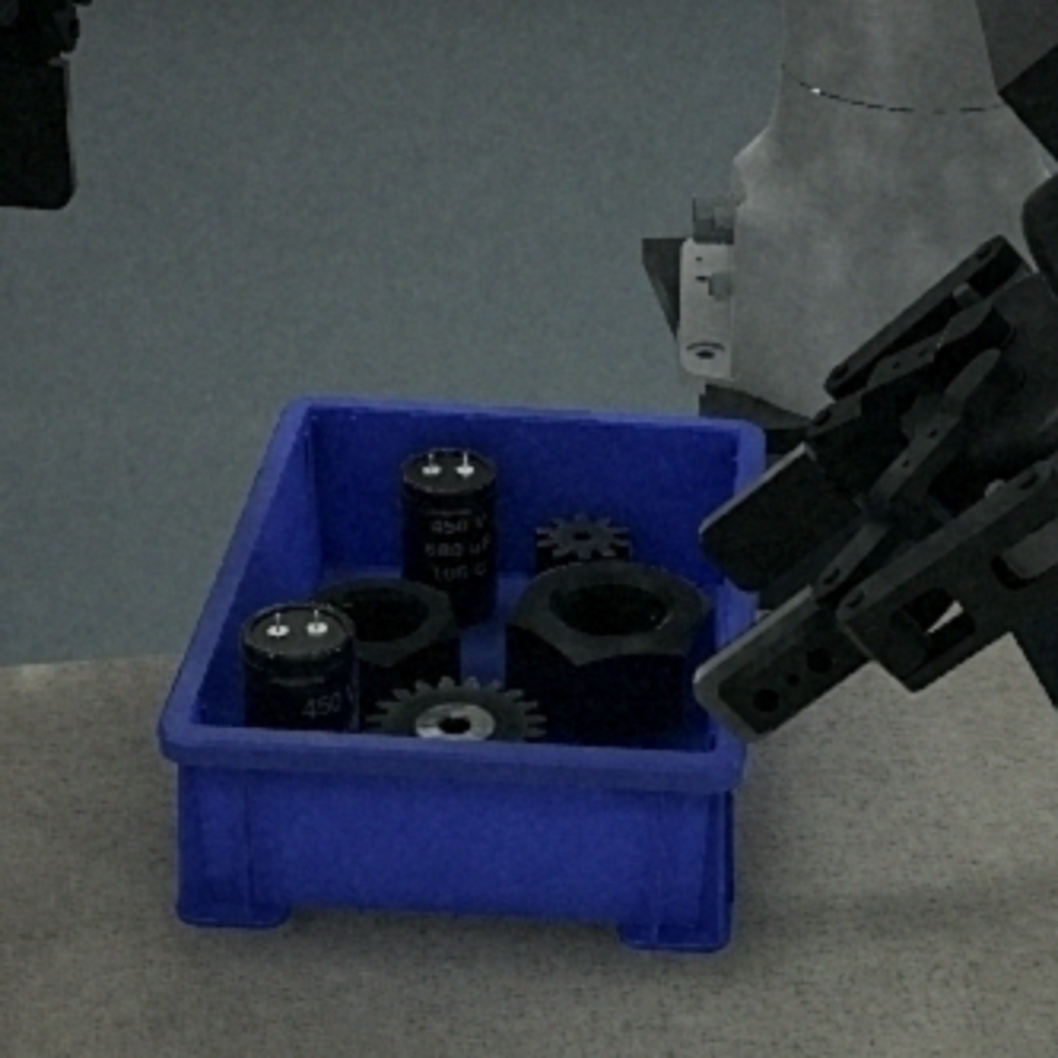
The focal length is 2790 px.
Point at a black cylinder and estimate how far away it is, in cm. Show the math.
Pixel: (433, 522)
Edges: (400, 538), (498, 538)
Size in the image = 498 − 400 = 98 px
Real size ≈ 3.0 cm
Depth = focal length × real size ÷ size in the image = 2790 × 3.0 ÷ 98 = 85.4 cm
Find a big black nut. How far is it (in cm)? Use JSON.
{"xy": [592, 617], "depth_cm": 83.5}
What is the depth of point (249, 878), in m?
0.72
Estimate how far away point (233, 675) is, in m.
0.76
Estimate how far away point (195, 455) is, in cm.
258.8
